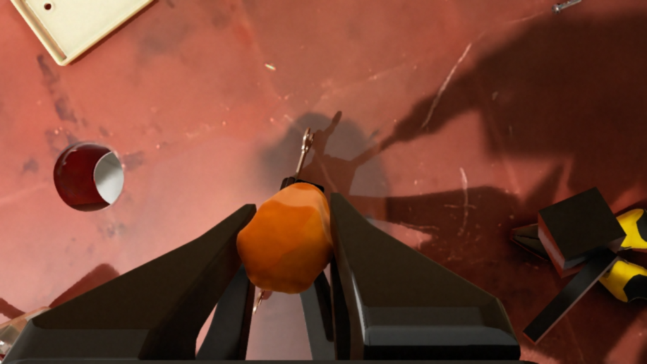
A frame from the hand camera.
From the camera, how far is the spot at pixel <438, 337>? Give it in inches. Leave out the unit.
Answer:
2.5
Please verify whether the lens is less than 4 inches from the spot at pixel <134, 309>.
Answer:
Yep
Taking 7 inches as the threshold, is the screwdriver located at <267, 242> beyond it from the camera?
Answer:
Nope
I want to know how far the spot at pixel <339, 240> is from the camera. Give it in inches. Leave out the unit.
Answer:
3.9
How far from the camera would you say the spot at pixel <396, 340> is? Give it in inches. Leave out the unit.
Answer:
2.5
